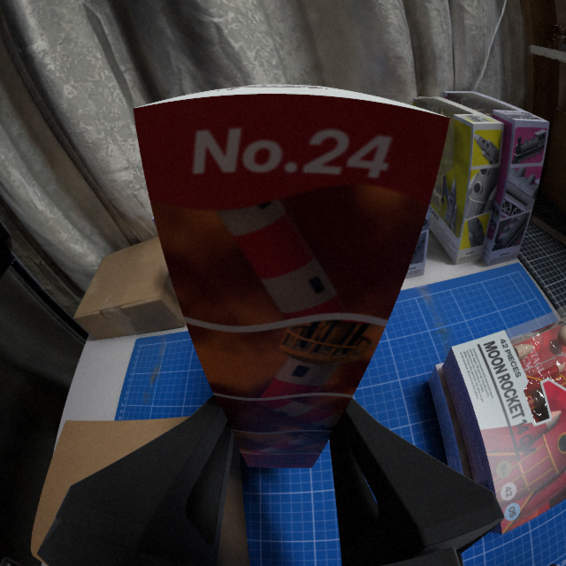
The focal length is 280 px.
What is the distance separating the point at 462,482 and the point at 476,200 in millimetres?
326

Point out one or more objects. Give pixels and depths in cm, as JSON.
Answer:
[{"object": "magenta figure box", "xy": [509, 197], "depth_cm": 23.8}, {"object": "red orange figure box", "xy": [282, 199], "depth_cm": 3.5}]

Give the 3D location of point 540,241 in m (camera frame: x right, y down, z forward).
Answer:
(0.415, -0.066, 0.307)

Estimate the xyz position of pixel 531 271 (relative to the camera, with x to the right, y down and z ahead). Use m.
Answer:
(0.351, -0.016, 0.282)

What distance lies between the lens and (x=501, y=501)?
98 millimetres

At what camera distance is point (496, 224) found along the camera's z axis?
27.0cm

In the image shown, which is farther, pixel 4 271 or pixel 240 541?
pixel 4 271

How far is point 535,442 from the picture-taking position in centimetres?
11.3

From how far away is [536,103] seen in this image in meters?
0.258

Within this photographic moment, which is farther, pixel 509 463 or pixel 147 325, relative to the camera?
pixel 147 325

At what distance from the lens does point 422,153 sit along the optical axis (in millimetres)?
30

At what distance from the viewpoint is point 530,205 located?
0.243 meters

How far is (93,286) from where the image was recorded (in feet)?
1.369

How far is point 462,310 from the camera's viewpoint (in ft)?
0.935

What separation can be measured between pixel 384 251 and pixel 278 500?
264 mm

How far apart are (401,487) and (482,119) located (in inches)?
12.97

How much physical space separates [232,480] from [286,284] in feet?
0.804

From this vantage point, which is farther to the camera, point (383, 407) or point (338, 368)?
point (383, 407)
